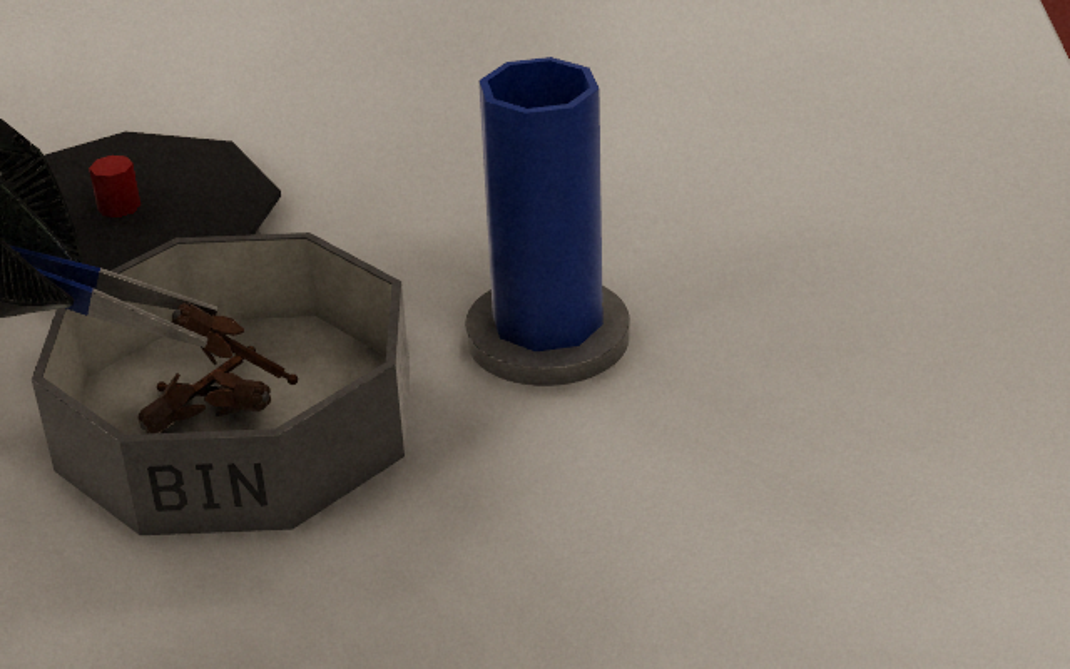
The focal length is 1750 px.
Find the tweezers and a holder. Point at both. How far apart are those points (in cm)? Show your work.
Tweezers: at (99, 298), depth ≈ 66.1 cm
Holder: at (555, 335), depth ≈ 76.5 cm
Offset in the image plane ≈ 17.4 cm
Depth offset = 76.5 - 66.1 = 10.4 cm
Total distance = √(offset in the image plane² + depth offset²) = √(17.4² + 10.4²) = 20.3 cm
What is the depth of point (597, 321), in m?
0.778
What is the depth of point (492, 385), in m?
0.766
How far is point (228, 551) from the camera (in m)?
0.684
